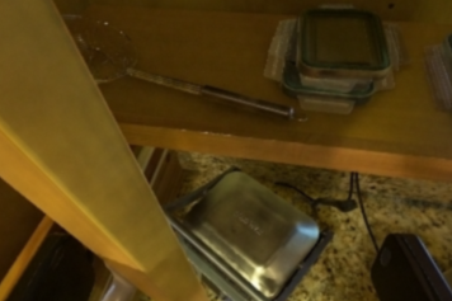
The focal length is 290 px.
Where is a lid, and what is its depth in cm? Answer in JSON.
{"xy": [363, 41], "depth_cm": 39.0}
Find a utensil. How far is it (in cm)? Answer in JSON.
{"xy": [211, 93], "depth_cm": 37.7}
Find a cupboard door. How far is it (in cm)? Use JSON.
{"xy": [32, 86], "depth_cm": 3.9}
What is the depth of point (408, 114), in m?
0.366
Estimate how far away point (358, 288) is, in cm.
72.8
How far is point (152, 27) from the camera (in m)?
0.512
